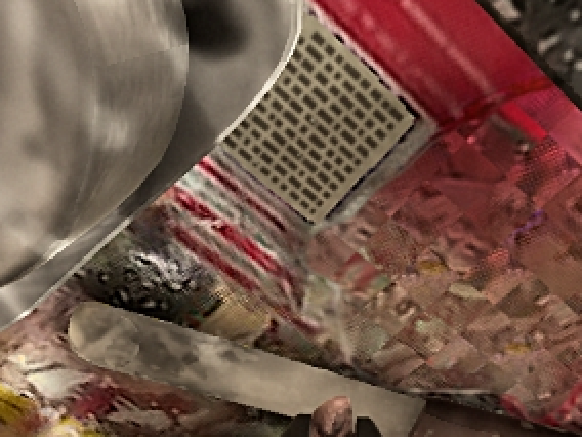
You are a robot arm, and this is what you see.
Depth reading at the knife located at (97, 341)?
About 17.1 cm

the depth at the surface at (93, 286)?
About 17.5 cm

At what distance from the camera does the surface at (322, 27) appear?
About 14.0 cm

